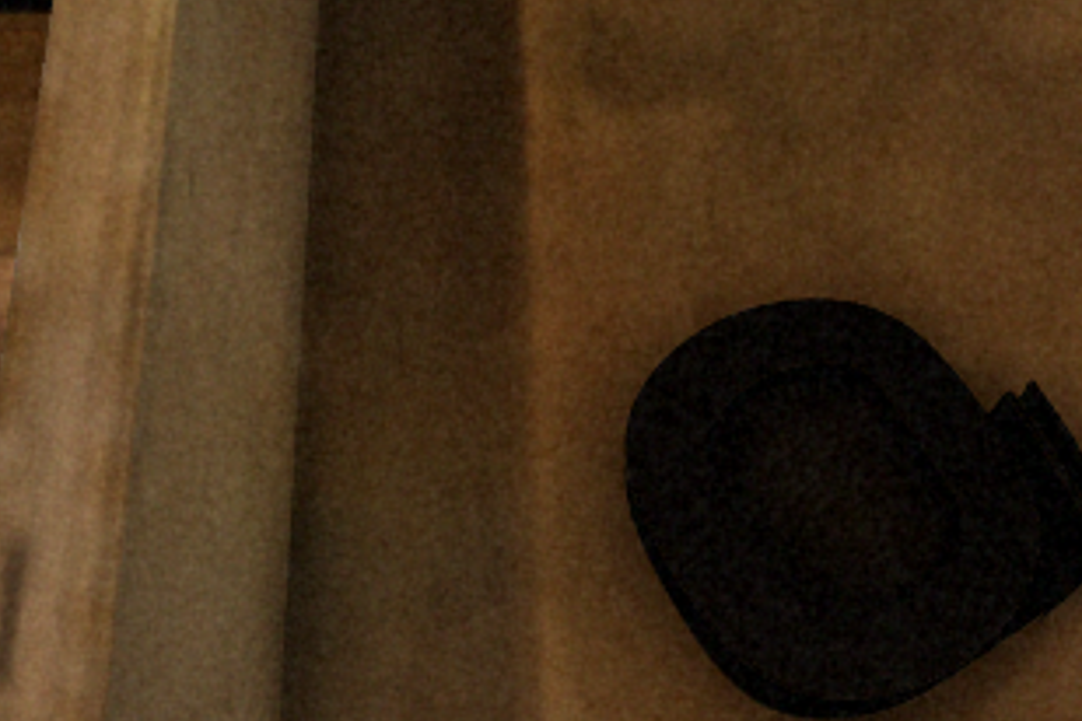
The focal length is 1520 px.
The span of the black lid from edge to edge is 5.5 centimetres.
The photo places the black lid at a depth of 22.6 centimetres.
